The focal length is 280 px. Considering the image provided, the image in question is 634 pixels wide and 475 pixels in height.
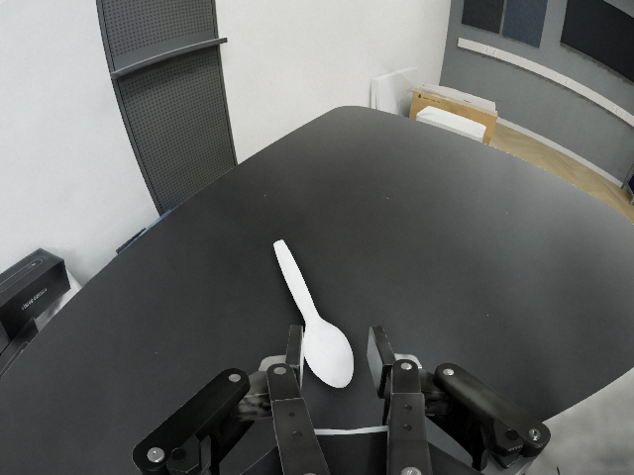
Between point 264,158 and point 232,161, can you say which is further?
point 232,161

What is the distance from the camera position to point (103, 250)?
0.579 m

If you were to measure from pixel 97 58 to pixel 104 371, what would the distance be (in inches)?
23.50

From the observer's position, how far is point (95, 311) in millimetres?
197

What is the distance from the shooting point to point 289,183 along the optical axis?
0.328 m

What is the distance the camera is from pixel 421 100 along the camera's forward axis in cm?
149.6

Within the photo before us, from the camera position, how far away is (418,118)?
121.0 centimetres

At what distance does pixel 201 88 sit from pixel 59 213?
48.1cm

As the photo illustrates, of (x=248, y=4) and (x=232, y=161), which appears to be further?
(x=232, y=161)

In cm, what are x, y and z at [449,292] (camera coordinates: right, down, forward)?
(11.4, 4.7, 21.8)

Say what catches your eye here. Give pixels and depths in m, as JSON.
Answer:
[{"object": "white spoon", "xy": [338, 371], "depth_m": 0.169}]

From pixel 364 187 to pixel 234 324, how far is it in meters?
0.212

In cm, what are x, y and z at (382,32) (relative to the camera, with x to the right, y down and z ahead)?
(37.8, -117.9, 126.7)

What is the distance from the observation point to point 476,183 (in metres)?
0.339

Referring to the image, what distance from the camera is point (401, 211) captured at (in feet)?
0.961

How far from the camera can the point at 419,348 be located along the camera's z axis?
18.4cm

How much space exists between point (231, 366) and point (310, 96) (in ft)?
3.603

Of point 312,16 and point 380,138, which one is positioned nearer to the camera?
point 380,138
